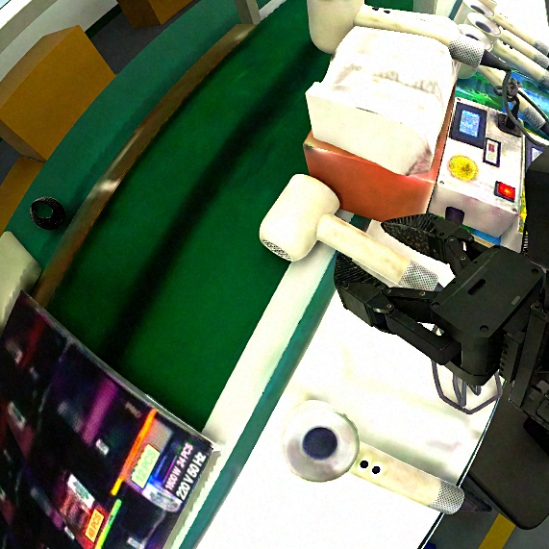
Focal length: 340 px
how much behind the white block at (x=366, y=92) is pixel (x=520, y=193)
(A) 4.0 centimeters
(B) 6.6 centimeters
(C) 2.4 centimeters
(B) 6.6 centimeters
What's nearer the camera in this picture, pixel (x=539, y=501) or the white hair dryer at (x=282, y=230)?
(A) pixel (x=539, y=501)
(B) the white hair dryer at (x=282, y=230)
(B) the white hair dryer at (x=282, y=230)
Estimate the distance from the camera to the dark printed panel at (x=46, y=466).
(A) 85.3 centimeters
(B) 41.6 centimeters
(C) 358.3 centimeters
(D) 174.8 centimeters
(B) 41.6 centimeters
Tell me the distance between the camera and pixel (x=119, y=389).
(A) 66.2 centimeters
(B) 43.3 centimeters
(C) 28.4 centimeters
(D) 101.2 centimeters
(B) 43.3 centimeters
